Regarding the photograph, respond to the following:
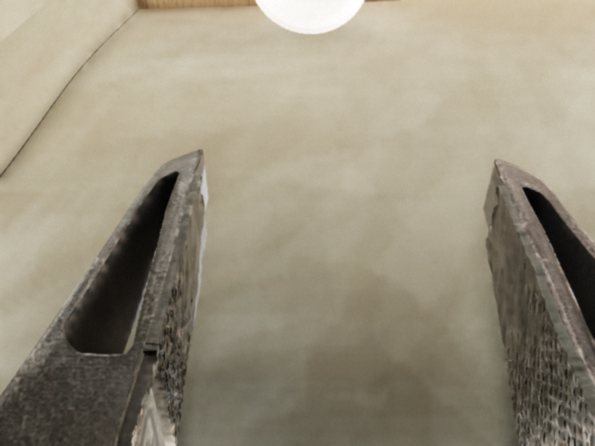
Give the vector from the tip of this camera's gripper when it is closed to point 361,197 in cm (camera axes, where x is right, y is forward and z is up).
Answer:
(0.7, 4.8, -0.2)

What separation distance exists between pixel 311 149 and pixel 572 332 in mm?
121

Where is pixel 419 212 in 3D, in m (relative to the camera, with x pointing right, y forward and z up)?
(0.030, 0.163, 0.003)

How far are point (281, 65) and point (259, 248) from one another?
0.110 m

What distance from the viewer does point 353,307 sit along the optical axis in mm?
135

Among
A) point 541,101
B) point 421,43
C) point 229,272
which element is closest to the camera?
point 229,272

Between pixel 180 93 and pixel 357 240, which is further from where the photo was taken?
pixel 180 93

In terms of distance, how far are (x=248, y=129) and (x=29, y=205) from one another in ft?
0.224

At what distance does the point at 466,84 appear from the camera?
220mm

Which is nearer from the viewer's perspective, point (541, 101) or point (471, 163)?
point (471, 163)

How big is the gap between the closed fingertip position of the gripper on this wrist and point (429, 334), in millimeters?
34

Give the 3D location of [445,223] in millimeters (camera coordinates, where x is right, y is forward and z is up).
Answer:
(36, 158, 0)

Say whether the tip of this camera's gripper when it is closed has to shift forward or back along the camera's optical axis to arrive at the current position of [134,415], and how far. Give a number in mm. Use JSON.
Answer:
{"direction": "back", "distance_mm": 51}

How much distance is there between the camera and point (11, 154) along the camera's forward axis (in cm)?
19.9

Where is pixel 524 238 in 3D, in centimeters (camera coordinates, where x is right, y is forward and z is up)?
(3.5, 10.0, -0.2)

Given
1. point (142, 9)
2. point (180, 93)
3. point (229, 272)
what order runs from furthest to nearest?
point (142, 9) → point (180, 93) → point (229, 272)

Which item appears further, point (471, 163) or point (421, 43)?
point (421, 43)

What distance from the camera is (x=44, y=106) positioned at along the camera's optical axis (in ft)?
0.718

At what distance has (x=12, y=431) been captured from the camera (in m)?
0.069

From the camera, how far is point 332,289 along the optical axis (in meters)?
0.140

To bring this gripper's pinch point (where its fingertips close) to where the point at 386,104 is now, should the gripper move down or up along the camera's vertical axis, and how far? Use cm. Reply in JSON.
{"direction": "up", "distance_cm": 3.0}

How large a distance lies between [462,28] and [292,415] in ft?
0.656

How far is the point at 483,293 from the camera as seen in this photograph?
0.135m

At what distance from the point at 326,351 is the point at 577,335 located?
0.053m

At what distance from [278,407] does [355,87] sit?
0.137 metres

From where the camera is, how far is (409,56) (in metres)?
0.243

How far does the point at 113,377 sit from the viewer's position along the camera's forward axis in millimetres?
76
